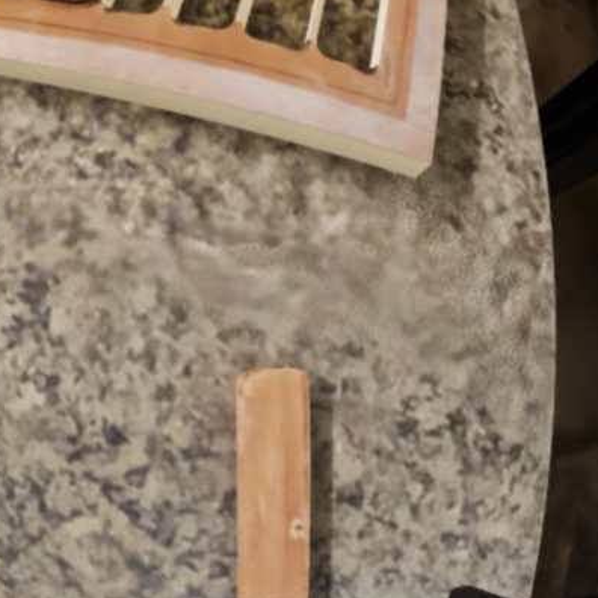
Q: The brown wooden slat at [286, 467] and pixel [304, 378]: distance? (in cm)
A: It's about 2.6 cm.
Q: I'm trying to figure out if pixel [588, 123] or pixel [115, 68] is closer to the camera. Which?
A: It's pixel [115, 68].
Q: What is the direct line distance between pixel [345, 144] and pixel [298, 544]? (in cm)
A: Close to 12.0 cm.
